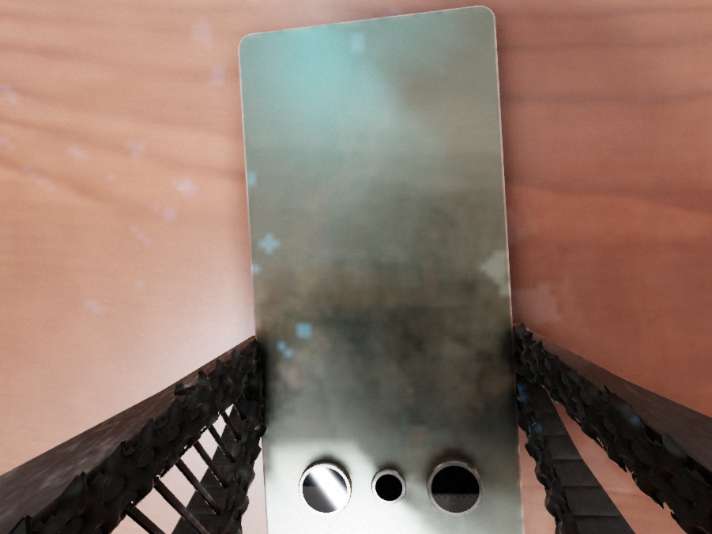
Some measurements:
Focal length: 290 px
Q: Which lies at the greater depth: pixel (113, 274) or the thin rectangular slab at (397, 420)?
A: pixel (113, 274)
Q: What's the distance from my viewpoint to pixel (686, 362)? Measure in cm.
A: 9.3
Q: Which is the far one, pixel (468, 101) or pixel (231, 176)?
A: pixel (231, 176)
